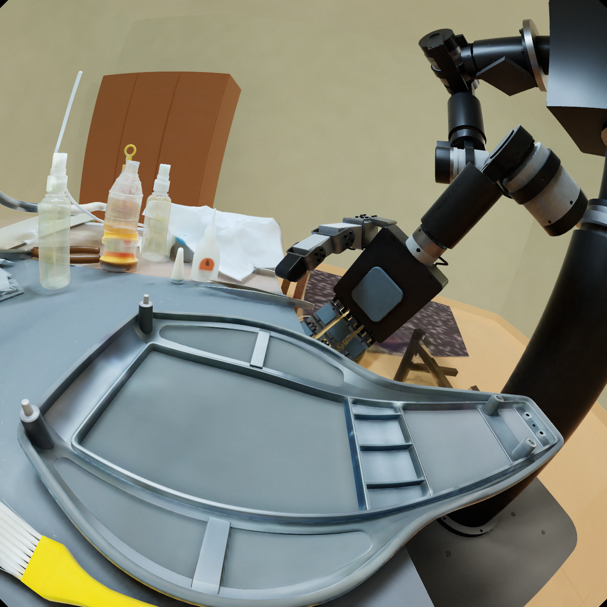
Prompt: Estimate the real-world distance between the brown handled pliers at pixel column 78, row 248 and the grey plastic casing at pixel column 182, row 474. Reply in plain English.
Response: Looks like 33.8 cm.

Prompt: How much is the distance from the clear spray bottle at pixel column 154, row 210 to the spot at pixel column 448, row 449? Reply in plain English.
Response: Close to 37.3 cm.

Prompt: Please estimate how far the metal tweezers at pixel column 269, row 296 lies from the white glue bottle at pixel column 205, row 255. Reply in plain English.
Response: I'd say 8.6 cm.

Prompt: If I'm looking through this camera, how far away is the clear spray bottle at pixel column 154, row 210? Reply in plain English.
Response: Approximately 31.2 cm.

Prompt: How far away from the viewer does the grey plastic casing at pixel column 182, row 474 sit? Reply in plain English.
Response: Roughly 10.3 cm from the viewpoint.

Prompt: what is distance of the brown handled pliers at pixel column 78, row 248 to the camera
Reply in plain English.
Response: It's 29.4 cm away.

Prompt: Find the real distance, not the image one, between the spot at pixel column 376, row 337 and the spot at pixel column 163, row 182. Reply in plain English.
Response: Looks like 33.9 cm.

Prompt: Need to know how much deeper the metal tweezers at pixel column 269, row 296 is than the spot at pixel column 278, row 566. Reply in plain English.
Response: Something like 23.2 cm.

